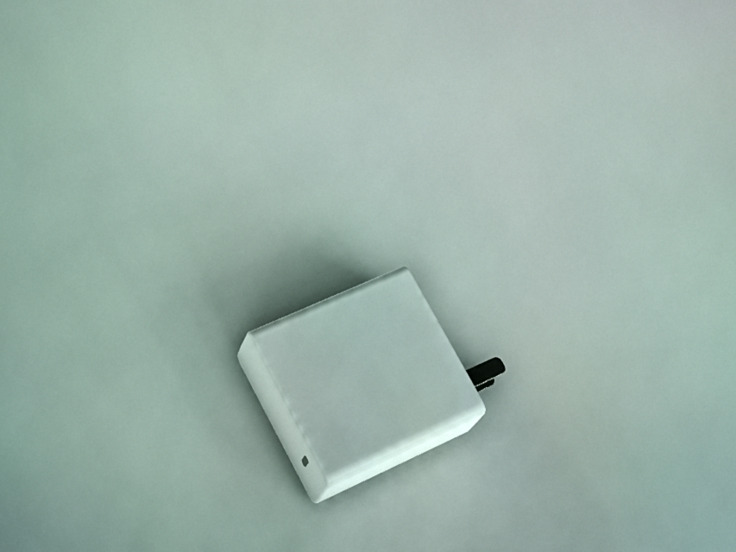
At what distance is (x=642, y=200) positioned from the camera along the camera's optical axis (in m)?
0.647

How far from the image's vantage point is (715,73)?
67.8cm

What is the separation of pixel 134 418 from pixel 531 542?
0.465ft

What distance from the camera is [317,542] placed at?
566mm

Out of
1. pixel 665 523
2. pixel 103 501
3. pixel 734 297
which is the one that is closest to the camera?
pixel 103 501

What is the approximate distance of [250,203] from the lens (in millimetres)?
608

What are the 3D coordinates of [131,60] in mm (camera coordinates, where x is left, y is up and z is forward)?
(86, 78, 619)

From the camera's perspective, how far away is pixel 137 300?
584 mm

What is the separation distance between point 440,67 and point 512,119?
0.034m

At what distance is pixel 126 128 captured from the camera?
0.608 meters

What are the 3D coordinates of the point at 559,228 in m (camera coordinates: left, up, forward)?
(-0.071, 0.018, 0.634)

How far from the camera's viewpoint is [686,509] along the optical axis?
0.602 metres

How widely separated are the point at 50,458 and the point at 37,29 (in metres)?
0.161

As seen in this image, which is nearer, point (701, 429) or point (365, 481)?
point (365, 481)

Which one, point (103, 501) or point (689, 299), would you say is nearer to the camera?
point (103, 501)

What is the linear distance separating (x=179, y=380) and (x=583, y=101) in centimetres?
19.7

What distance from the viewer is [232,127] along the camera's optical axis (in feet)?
2.029
